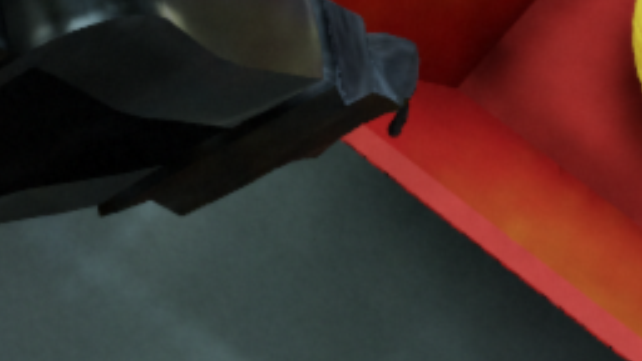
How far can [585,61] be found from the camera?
1.516 ft

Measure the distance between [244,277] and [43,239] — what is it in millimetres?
25

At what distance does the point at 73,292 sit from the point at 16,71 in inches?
6.62

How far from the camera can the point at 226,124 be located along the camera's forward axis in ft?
1.143

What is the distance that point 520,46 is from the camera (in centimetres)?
46.5

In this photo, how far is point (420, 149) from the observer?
0.427 metres

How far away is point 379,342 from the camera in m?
0.460

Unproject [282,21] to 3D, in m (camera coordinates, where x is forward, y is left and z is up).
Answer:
(0.340, 0.003, 0.013)

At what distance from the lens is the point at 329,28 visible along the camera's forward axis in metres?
0.353

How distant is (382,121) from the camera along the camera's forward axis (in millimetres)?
429

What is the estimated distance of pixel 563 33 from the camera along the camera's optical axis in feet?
1.523

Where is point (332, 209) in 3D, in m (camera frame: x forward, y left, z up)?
(0.468, -0.001, -0.003)

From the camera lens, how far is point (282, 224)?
46.9 cm

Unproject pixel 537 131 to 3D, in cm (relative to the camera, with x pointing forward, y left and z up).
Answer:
(46.0, -2.4, 0.5)
